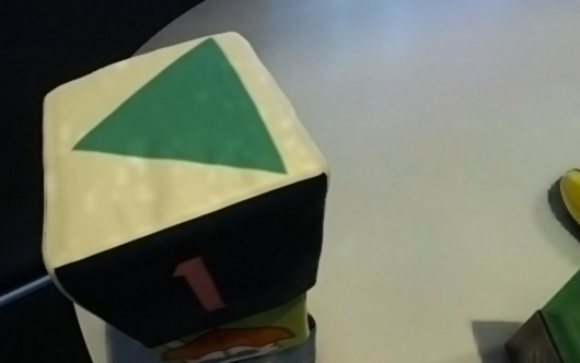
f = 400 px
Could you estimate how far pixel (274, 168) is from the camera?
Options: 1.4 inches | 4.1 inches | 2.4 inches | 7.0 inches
4.1 inches
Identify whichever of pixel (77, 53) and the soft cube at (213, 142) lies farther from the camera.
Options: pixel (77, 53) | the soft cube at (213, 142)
pixel (77, 53)
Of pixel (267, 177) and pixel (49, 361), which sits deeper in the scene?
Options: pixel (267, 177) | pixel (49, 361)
pixel (49, 361)
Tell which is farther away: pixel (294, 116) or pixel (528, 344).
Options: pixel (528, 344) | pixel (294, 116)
pixel (528, 344)
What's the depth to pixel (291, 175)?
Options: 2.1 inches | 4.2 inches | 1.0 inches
4.2 inches
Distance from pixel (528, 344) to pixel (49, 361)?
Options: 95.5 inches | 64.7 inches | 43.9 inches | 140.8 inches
43.9 inches
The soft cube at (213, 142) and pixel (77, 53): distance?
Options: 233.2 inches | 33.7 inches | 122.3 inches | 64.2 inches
33.7 inches
